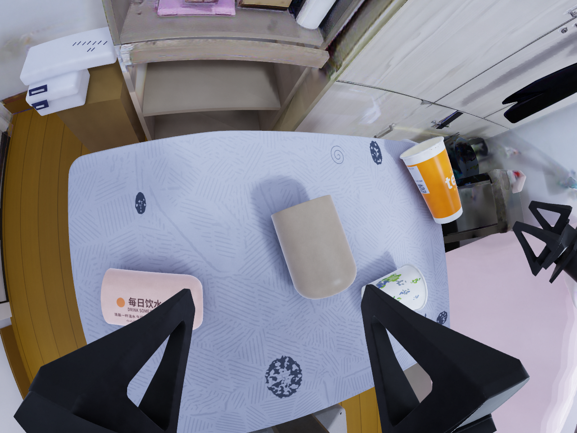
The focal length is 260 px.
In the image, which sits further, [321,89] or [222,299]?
[321,89]

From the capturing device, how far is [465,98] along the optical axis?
0.650 meters

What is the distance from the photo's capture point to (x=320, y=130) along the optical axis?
2.824 ft

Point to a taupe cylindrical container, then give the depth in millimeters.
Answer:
[318,233], 263 millimeters

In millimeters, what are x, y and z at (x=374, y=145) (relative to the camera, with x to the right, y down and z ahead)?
(145, -118, 403)

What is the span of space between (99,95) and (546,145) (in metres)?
1.788

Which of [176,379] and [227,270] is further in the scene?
[227,270]

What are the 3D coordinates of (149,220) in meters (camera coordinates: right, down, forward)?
(-0.165, 0.005, 0.274)

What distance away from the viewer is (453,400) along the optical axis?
0.042 metres

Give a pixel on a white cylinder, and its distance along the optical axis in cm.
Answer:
(308,17), 46.5 cm

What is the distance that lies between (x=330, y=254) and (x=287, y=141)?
174 millimetres

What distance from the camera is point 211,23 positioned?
42.5 centimetres

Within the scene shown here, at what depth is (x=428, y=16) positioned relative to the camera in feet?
1.090

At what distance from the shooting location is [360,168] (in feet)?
1.265

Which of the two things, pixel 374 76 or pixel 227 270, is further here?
pixel 374 76

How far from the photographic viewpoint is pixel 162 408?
7.2cm

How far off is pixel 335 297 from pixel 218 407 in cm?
22.3

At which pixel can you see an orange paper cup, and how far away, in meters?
(429,170), 0.364 meters

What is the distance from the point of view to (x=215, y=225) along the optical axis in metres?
0.301

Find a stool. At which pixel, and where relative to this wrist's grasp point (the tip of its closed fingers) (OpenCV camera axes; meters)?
[510,210], offset (0.856, -0.060, 0.617)

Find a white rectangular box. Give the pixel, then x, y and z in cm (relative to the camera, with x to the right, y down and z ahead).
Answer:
[49,53], at (-63.3, -43.1, 36.8)

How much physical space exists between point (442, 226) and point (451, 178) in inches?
38.37
